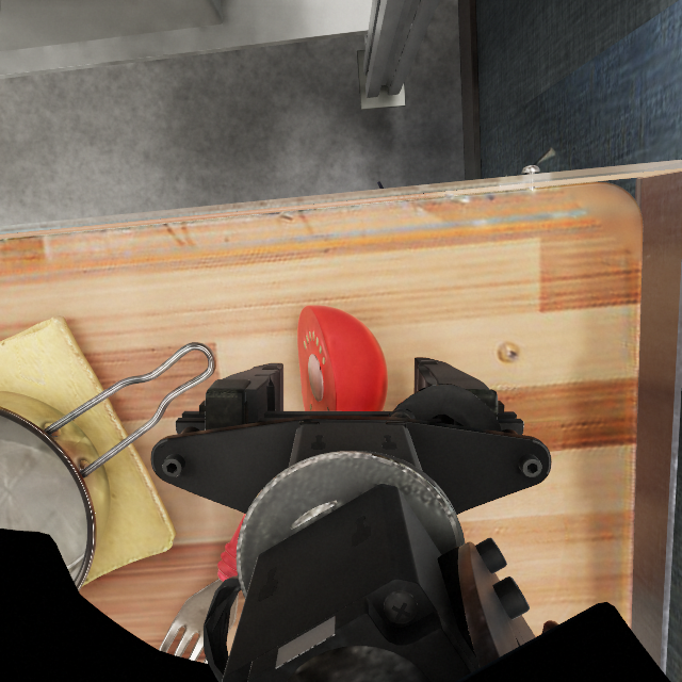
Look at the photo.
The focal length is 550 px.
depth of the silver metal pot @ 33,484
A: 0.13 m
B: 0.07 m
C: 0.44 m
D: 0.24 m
D
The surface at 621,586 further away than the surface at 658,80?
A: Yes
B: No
B
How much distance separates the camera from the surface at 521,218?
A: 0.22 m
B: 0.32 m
A
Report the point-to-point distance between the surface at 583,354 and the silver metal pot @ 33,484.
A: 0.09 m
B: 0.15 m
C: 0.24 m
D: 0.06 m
C
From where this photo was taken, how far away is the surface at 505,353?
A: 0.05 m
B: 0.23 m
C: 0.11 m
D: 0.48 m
B
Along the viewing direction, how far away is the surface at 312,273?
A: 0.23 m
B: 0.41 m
A
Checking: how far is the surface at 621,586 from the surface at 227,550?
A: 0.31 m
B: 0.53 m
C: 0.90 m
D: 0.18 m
D
